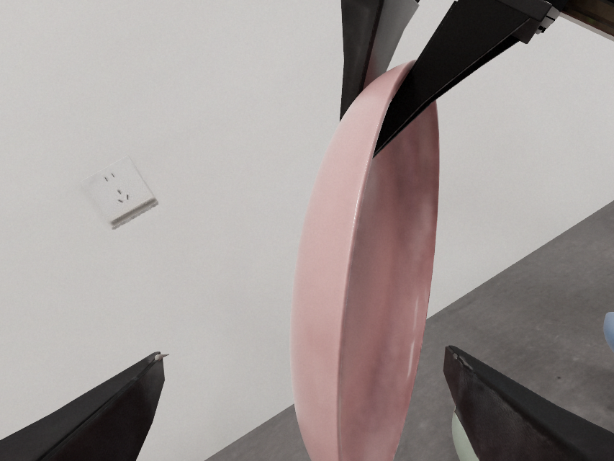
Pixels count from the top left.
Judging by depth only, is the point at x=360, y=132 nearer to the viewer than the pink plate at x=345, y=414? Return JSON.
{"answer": true}

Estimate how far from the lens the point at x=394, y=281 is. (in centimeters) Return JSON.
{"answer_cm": 26.5}

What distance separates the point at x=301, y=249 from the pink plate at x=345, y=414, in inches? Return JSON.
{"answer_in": 4.7}

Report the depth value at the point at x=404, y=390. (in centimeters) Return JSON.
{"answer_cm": 23.9}

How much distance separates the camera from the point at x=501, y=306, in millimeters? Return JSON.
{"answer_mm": 659}

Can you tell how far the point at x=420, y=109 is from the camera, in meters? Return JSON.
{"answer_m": 0.165}

